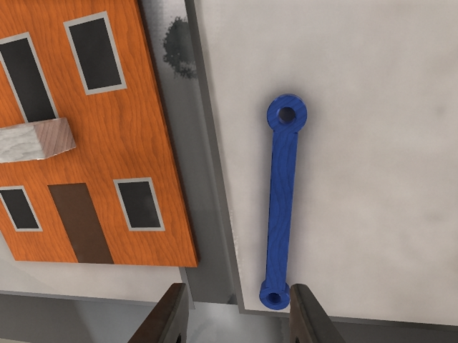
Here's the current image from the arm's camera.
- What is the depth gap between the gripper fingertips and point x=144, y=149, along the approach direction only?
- 10.7 cm.
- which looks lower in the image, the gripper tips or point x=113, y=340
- Point x=113, y=340.
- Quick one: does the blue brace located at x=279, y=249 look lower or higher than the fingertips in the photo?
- Higher.
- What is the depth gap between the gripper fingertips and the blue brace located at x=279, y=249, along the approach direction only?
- 7.5 cm.
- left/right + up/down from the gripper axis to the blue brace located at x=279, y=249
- Right: 2.7 cm; down: 5.1 cm.
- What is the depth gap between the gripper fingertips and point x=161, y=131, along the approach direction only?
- 10.6 cm.
